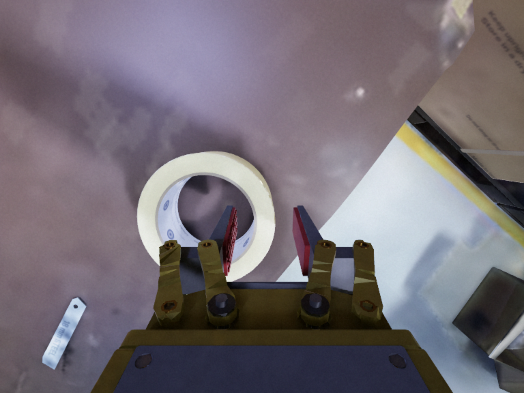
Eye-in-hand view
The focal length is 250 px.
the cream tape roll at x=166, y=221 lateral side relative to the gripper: Left.
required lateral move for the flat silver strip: Left.
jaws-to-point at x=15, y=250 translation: 9.9 inches to the left, then 2.1 inches down, then 1.5 inches forward.
